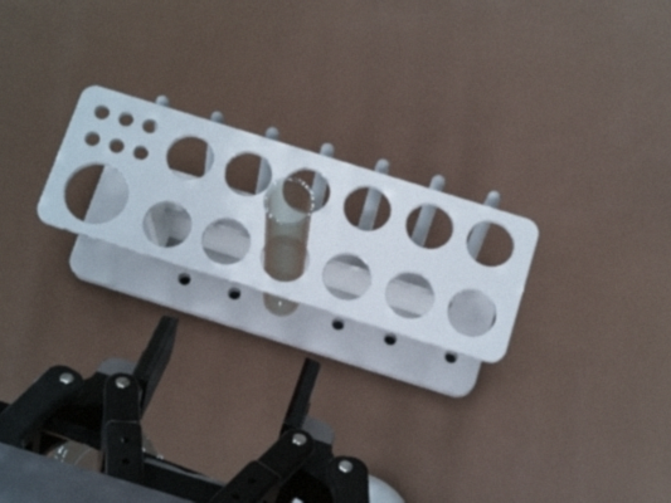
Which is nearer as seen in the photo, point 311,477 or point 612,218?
point 311,477

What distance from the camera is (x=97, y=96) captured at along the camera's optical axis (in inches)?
24.73

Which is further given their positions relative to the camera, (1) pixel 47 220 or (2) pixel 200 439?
(2) pixel 200 439

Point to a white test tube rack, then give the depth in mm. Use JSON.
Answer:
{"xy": [383, 325], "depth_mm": 606}

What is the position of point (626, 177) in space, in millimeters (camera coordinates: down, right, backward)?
(-40, 156, -739)

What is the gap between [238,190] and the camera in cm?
71.2

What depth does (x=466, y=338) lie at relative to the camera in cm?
60.6

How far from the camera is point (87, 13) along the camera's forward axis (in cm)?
74.8

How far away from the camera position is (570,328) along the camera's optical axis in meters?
0.71

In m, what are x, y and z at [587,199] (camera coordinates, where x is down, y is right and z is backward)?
(-0.028, 0.135, -0.734)

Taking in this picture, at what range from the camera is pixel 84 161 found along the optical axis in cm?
61.9

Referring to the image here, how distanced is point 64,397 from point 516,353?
0.30m

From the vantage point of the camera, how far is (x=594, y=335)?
714 mm

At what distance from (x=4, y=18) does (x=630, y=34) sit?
0.34 metres

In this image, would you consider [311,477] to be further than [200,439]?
No

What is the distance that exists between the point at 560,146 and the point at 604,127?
27 mm

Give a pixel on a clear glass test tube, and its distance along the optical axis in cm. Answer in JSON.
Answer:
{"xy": [285, 238], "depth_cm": 55.1}

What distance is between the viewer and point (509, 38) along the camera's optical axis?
758 mm

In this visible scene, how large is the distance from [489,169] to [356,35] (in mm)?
104
